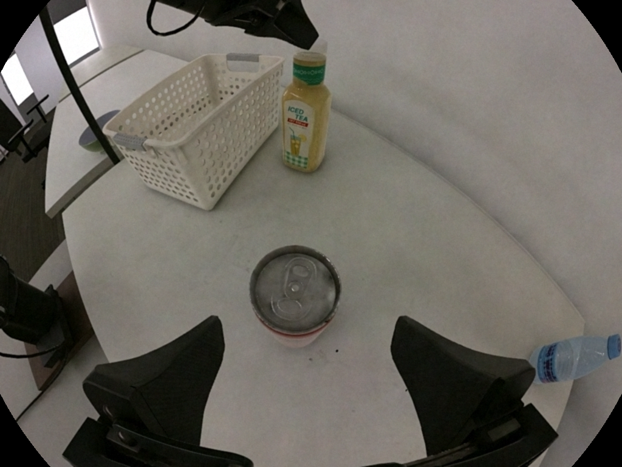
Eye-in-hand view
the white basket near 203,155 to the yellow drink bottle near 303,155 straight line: 151 millimetres
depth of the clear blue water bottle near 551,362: 184 millimetres
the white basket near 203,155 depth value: 257 millimetres
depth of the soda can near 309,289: 140 millimetres
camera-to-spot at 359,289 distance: 291 millimetres
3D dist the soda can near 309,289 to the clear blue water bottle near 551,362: 379 millimetres
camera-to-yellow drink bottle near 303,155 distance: 350 millimetres
